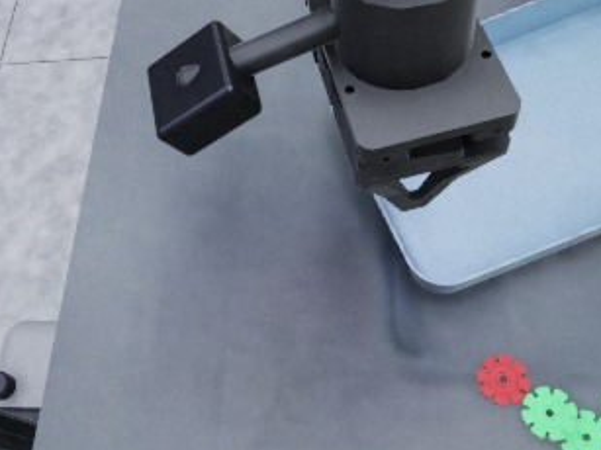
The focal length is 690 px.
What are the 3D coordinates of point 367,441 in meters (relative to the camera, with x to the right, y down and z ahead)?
(0.042, 0.138, 0.453)

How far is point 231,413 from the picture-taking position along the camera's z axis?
1.542 ft

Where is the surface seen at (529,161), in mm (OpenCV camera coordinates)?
(168, -48, 517)

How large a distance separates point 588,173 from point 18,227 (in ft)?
3.957

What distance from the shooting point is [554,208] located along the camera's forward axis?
500 millimetres

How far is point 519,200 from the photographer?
505 mm

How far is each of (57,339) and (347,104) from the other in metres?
0.332

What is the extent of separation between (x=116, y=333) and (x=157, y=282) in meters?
0.047

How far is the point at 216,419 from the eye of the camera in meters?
0.470

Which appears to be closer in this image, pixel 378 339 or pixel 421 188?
pixel 421 188

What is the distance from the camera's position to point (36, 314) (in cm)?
132.8

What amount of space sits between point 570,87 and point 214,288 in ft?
1.028

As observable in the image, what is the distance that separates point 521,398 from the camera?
17.75 inches

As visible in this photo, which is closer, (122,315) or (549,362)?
(549,362)

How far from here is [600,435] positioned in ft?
1.436

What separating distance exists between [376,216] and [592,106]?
0.184 meters

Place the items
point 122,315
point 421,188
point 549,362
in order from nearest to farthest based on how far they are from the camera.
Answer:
point 421,188, point 549,362, point 122,315

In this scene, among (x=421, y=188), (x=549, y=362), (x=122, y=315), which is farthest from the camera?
(x=122, y=315)

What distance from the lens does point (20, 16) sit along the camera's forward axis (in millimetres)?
1663

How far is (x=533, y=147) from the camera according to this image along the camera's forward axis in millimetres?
521

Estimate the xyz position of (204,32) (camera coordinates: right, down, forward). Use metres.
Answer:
(-0.040, -0.080, 0.280)

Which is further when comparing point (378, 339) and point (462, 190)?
point (462, 190)

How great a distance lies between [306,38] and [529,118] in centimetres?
31.5
